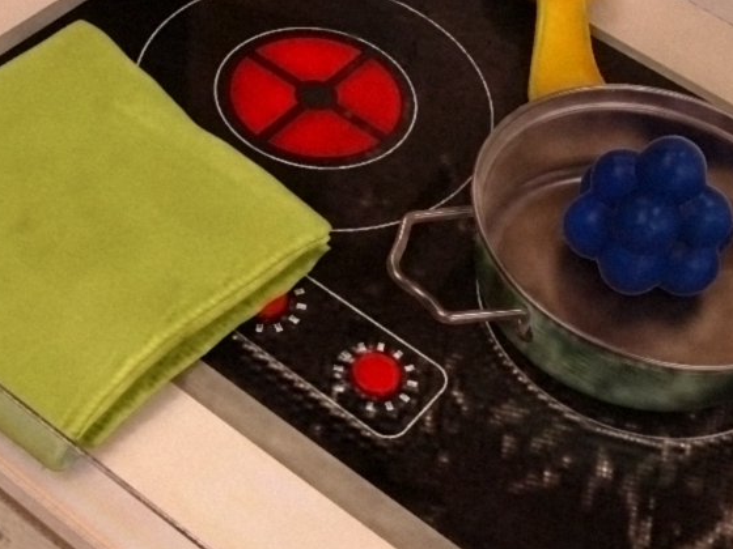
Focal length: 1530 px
Where along the depth axis is the blue berries at (x=665, y=191), counting from the camera?
[A] 40.2 centimetres
[B] 74.0 centimetres
Answer: A
Work out how much farther the spot at (x=0, y=522) lies from the camera than the spot at (x=56, y=424) does.
[A] 5.6 centimetres
[B] 11.5 centimetres
Answer: A
What's the camera depth reading for the spot at (x=580, y=494)?
[A] 37.6 centimetres
[B] 17.8 centimetres
[C] 4.0 centimetres
[D] 8.5 centimetres
Answer: A
For the spot at (x=495, y=79) and the spot at (x=610, y=247), how much farther from the camera is the first?
[A] 6.1 centimetres
[B] 11.0 centimetres
[C] 1.9 centimetres
[D] 3.4 centimetres
Answer: A
distance from camera to the spot at (x=521, y=493)?
[A] 70.8 centimetres
[B] 133.9 centimetres
[C] 19.8 centimetres
[D] 37.4 centimetres
Answer: D
distance from camera to the spot at (x=240, y=292)?
[A] 24.2 centimetres
[B] 39.2 centimetres
Answer: B
Length of the straight line joining the spot at (x=521, y=493) and the blue berries at (x=665, y=191)?
[A] 15.1 centimetres
[B] 8.9 centimetres
[C] 25.7 centimetres
Answer: B
